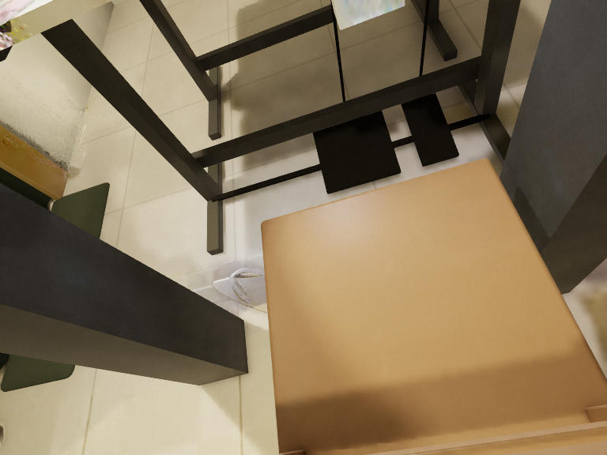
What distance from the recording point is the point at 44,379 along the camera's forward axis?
1.075 m

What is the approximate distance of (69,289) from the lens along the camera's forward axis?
0.467 metres

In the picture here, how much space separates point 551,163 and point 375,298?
10.76 inches

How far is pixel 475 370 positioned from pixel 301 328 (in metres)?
0.205

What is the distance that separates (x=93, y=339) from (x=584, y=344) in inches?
24.16

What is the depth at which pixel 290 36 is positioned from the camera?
1.315 meters

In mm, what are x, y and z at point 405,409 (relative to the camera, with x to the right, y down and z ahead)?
(111, 197, 384)

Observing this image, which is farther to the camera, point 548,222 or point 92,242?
point 92,242

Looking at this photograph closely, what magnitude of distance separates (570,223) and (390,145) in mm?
623

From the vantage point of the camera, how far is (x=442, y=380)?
386mm

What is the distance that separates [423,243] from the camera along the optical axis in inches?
18.30

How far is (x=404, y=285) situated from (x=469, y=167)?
0.197 metres

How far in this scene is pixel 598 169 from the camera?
1.186 ft

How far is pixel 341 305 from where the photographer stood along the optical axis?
1.505 ft

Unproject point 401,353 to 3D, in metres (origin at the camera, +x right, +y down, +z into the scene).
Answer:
(0.113, 0.146, 0.411)

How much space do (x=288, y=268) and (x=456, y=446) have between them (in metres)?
0.325

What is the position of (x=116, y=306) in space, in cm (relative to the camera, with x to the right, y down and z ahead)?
(-28.4, 12.0, 53.9)

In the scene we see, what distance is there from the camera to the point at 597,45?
310 millimetres

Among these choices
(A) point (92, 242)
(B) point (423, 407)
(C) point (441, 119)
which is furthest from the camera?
(C) point (441, 119)

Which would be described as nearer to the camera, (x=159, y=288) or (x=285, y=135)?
(x=159, y=288)

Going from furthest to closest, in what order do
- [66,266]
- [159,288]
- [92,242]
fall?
[159,288] > [92,242] > [66,266]

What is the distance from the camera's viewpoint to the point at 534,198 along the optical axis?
50.4 cm

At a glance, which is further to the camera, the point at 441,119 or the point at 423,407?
the point at 441,119
